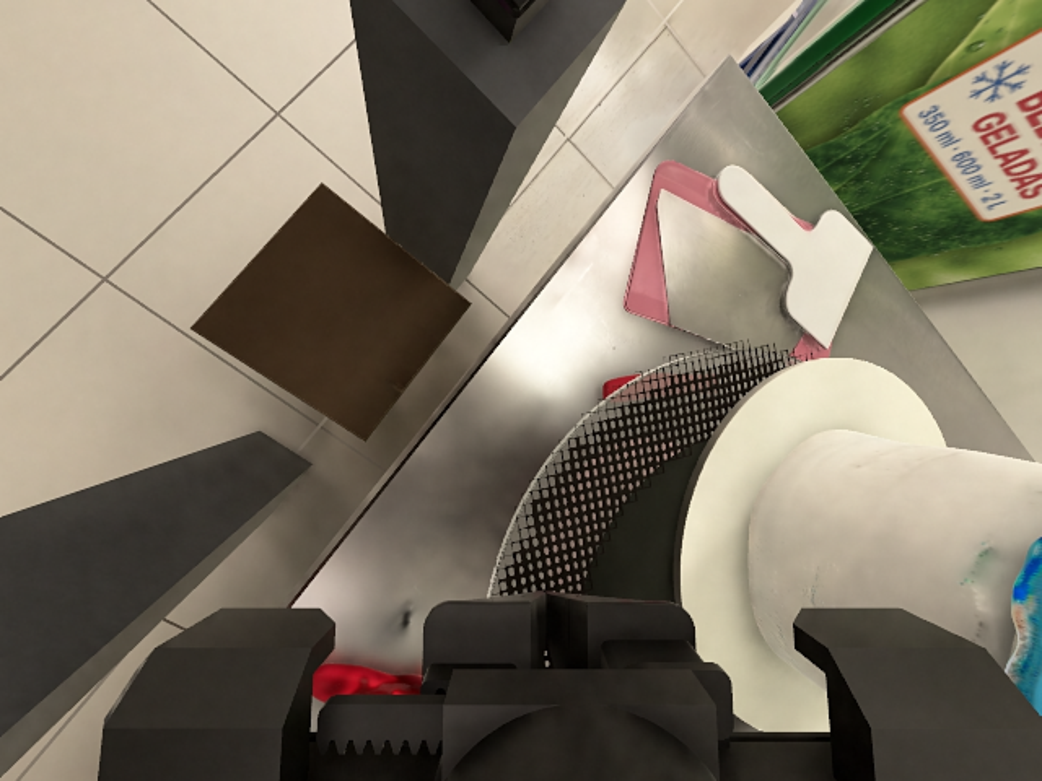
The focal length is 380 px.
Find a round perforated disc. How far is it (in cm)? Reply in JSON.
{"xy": [562, 445], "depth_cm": 17.5}
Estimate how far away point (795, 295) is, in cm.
32.4
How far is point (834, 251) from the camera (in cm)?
34.0
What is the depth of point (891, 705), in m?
0.073
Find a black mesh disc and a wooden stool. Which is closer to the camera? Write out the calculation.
Black mesh disc: at (645, 532), depth ≈ 18.5 cm
Wooden stool: at (344, 308), depth ≈ 53.5 cm
Comparison: 18.5 < 53.5
Closer: black mesh disc
